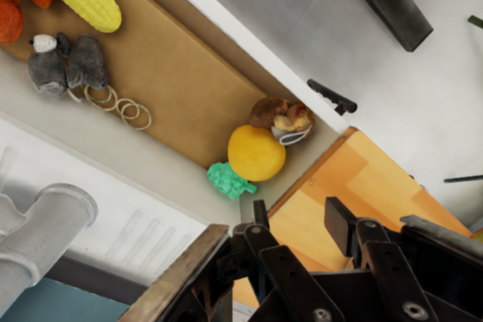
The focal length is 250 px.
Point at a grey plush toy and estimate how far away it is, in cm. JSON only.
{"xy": [82, 61], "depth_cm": 24.0}
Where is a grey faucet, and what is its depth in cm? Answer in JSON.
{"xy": [2, 228], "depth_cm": 17.5}
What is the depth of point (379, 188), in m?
0.25
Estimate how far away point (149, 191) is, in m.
0.24
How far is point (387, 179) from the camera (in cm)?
25.0
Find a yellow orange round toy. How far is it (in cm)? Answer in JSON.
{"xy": [246, 157], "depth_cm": 26.5}
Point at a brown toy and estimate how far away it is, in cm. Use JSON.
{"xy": [280, 111], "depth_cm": 25.4}
